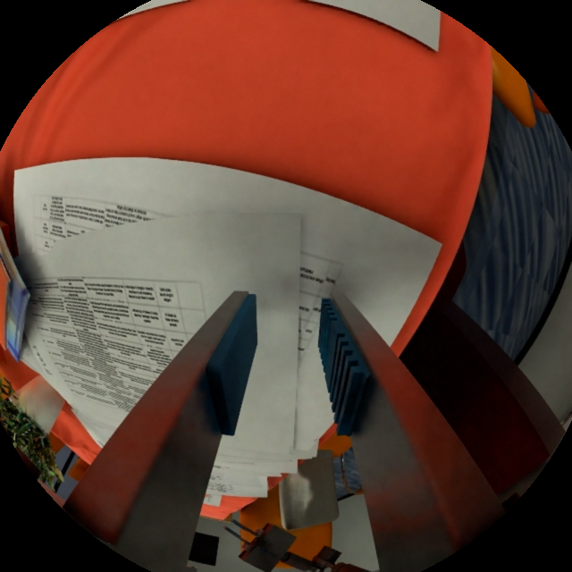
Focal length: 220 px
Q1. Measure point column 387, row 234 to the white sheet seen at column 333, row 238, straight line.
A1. Just about 0.025 m.

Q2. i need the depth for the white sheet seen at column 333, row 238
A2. 0.091 m, roughly.

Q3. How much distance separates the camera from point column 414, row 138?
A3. 0.077 m or so.

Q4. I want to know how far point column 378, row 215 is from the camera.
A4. Looks like 0.085 m.

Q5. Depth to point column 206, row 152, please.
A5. The camera is 0.084 m from point column 206, row 152.

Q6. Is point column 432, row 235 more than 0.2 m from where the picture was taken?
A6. no

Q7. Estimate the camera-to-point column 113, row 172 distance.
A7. I'd say 0.079 m.

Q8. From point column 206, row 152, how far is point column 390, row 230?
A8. Looks like 0.092 m.

